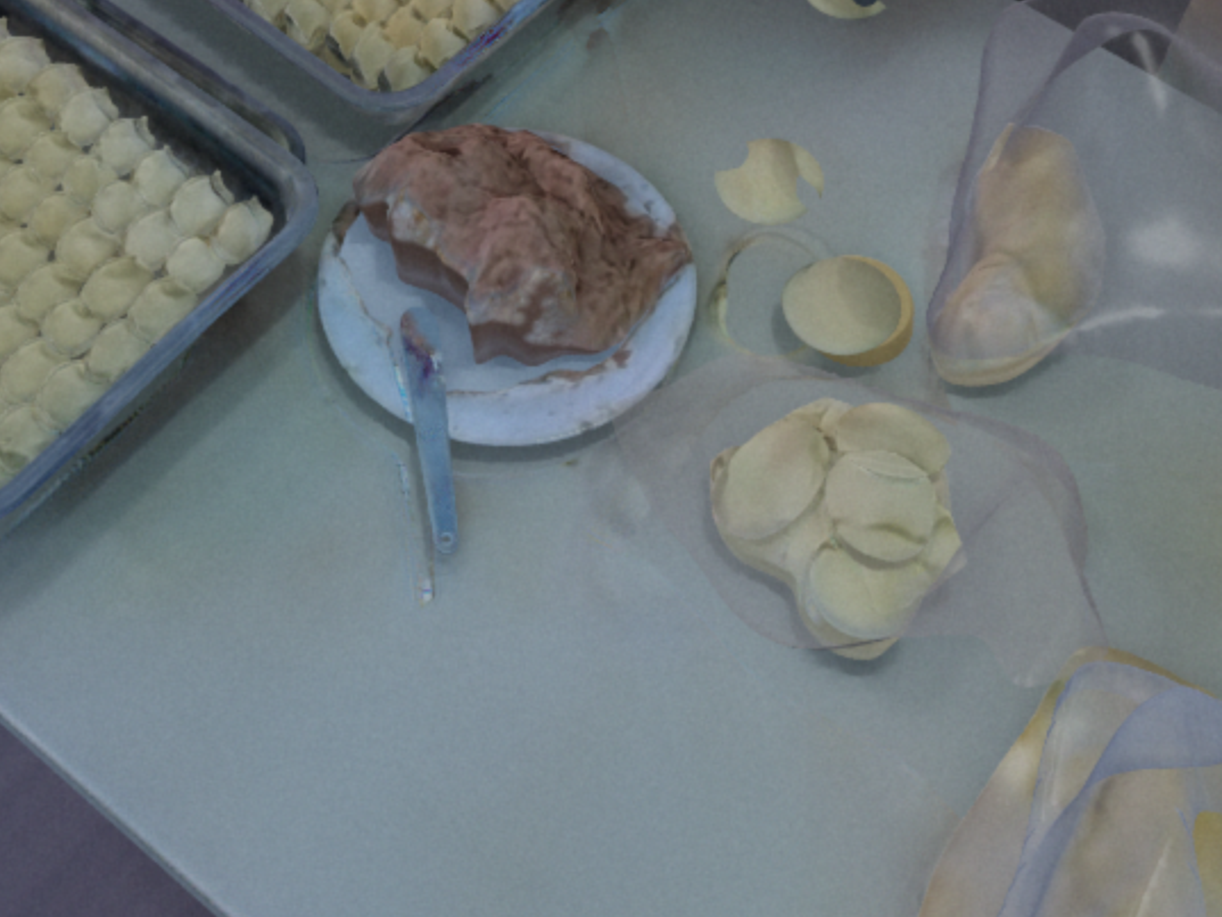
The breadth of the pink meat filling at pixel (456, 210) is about 11.5 cm.
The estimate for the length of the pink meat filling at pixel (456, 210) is 17.9 cm.
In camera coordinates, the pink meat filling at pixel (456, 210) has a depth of 102.4 cm.
